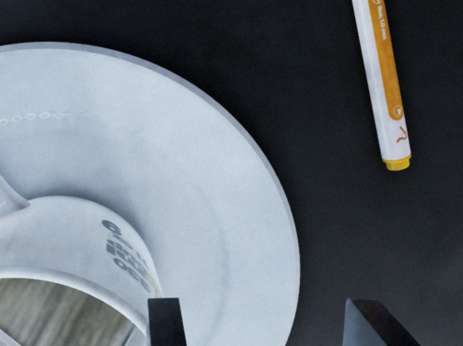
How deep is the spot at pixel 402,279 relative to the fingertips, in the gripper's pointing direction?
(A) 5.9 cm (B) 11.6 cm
(B) 11.6 cm

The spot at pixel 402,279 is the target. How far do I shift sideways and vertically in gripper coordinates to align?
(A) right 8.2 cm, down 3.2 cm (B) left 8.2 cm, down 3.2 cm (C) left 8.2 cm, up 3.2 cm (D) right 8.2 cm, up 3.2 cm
(A) right 8.2 cm, down 3.2 cm

